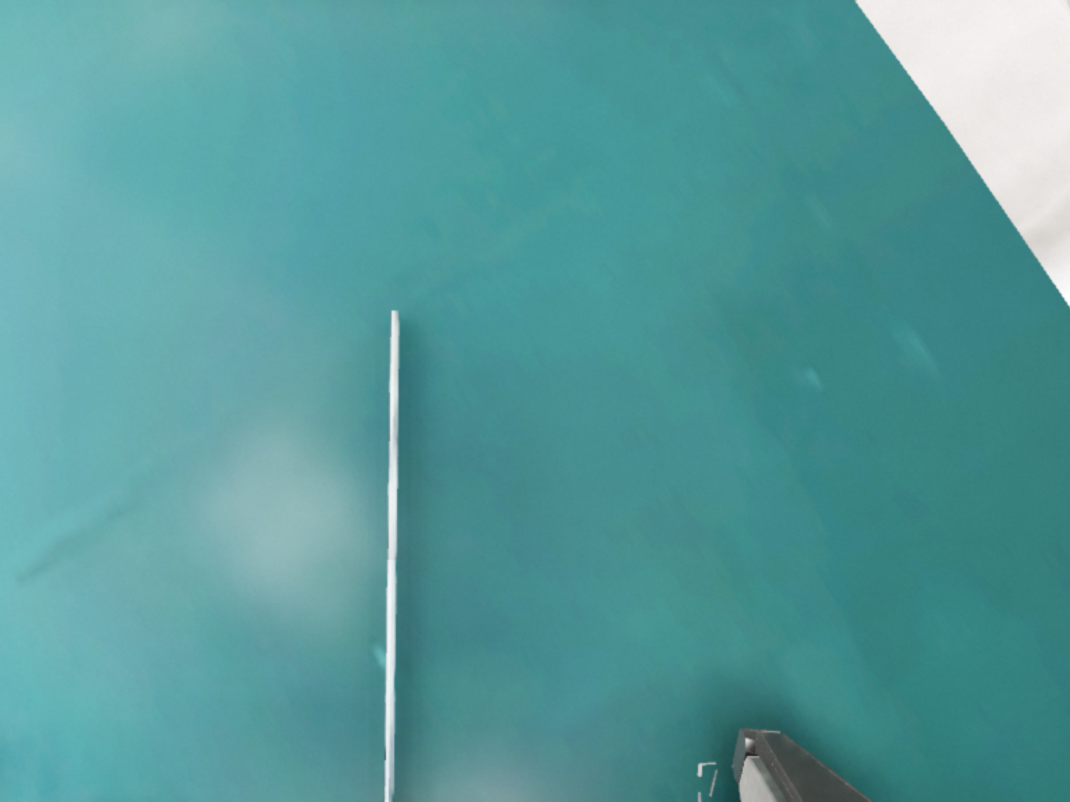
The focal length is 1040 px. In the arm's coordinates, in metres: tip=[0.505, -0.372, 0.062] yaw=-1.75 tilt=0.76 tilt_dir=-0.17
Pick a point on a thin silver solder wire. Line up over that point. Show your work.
Thin silver solder wire: pixel (392, 435)
Spot straight below the gripper: (369, 729)
Error right in the image ≈ 0.002 m
Error up in the image ≈ 0.030 m
Image right, in the arm's axes = (cos(yaw), sin(yaw)) = (cos(-1.75), sin(-1.75)) = (-0.178, -0.984)
Image up, in the arm's axes = (-sin(yaw), cos(yaw)) = (0.984, -0.178)
Move = error right × image right + error up × image up = 0.002 × (-0.178, -0.984) + 0.030 × (0.984, -0.178) = (0.029, -0.007) m
New position = tip + move = (0.505, -0.372) + (0.029, -0.007) = (0.534, -0.379) m
Length of the move = √(0.029² + (-0.007)²) = 0.030 m
Lined up before moving (within 0.02 m)? 0.030 ≥ 0.02, so no
